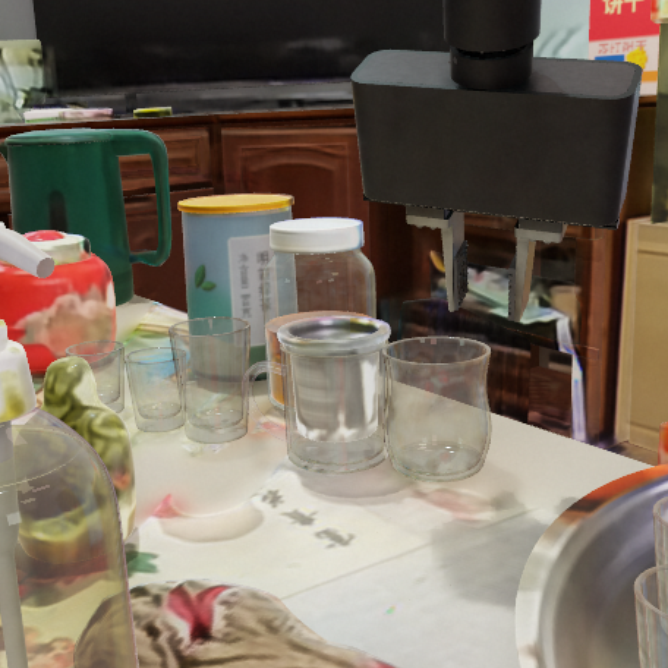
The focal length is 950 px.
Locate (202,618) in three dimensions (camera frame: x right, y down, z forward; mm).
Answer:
(-55, 119, 396)

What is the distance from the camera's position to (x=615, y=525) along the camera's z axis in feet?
1.649

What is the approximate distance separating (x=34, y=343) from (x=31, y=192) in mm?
304

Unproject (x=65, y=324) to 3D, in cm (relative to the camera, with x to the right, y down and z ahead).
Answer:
(-25.4, -0.9, 89.0)

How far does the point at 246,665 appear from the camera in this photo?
1.207 ft

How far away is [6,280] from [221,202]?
223 mm

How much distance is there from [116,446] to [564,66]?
12.37 inches

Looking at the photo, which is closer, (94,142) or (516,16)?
(516,16)

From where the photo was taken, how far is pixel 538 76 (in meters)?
0.494

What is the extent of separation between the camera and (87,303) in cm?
90.1

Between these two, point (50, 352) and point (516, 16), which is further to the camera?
point (50, 352)

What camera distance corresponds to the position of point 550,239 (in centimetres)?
53.0

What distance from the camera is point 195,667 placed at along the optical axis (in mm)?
364

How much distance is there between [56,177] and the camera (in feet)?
3.655

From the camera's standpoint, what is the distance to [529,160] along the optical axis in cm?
50.2

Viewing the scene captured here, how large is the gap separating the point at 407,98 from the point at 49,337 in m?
0.507

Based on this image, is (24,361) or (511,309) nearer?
(24,361)
